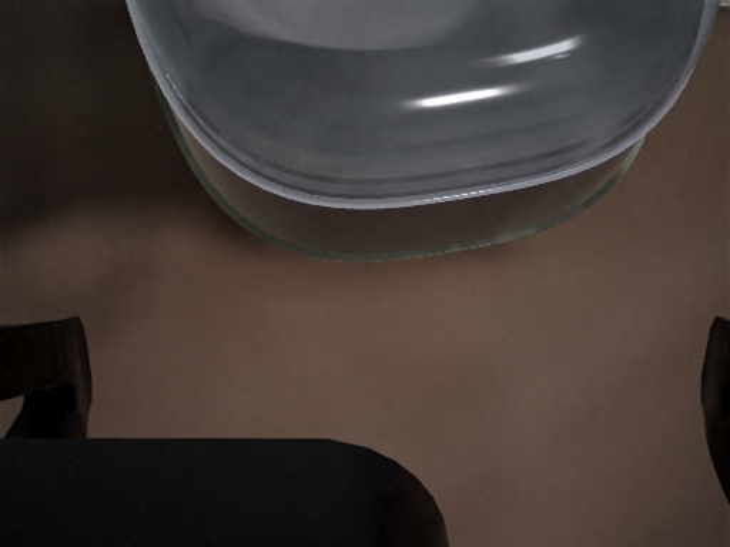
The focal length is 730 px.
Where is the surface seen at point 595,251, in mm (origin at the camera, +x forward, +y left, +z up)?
(187, -59, 6)

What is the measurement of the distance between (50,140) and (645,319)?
161mm

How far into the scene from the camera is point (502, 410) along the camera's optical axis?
7.09 inches

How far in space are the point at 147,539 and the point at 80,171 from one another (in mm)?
182

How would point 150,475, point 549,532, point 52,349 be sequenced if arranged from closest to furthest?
point 150,475 → point 52,349 → point 549,532

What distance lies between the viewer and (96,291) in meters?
0.185

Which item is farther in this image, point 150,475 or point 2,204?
point 2,204

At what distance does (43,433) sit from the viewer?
101 mm

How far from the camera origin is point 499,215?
121 mm

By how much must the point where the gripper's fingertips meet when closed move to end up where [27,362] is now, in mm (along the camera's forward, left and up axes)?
(-20, 47, 2)

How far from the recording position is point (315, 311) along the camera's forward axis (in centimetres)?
18.4

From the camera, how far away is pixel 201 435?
0.589 ft

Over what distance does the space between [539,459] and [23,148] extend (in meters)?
0.154

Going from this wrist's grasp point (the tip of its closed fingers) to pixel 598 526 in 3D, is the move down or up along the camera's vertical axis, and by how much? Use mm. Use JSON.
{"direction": "down", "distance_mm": 48}

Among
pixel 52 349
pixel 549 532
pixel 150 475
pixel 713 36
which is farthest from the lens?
pixel 713 36

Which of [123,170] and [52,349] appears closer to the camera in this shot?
[52,349]

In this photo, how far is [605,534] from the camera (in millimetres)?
175

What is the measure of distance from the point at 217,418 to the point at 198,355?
0.64 inches

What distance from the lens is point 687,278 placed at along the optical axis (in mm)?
185

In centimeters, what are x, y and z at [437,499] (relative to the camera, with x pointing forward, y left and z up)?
(17.7, -1.7, -5.5)

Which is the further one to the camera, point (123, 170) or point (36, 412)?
point (123, 170)

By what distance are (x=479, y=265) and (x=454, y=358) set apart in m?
0.025

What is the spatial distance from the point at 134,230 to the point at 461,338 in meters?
0.088

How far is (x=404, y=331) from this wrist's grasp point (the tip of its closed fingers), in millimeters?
72

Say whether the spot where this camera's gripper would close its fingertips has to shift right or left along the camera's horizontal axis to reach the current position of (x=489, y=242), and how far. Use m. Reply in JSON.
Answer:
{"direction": "right", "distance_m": 0.019}

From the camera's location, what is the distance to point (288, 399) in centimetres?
18.1

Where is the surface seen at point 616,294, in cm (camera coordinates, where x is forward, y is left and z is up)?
(18.5, -6.4, -0.5)
